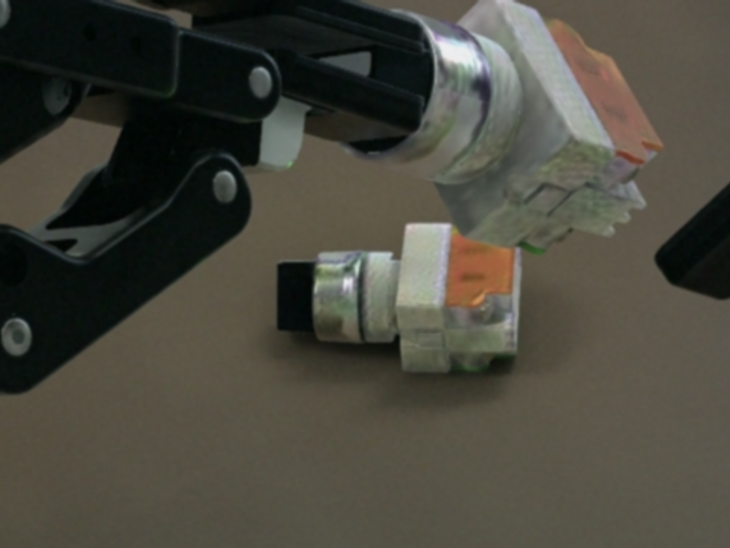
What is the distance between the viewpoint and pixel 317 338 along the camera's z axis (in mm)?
713

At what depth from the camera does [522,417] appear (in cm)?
68.5

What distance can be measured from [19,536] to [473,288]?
15.3cm

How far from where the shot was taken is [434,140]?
0.396 metres

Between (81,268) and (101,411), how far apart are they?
37.3 cm

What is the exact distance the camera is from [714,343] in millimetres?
704

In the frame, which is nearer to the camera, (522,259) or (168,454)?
(168,454)

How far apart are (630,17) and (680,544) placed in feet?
0.803

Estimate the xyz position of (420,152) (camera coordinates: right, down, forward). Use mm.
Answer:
(10, -21, 397)

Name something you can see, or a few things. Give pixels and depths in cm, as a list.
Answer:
- switch [475, 303]: 67.7 cm

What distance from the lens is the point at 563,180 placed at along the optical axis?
414 millimetres

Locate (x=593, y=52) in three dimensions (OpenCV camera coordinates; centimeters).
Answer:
(4.4, -4.3, 43.9)

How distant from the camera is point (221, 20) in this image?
1.226ft

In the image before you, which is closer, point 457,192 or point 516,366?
point 457,192

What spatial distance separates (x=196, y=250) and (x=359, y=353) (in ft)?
1.200

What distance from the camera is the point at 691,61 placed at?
804 millimetres

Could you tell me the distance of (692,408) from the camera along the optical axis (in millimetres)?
685

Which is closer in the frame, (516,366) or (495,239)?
(495,239)
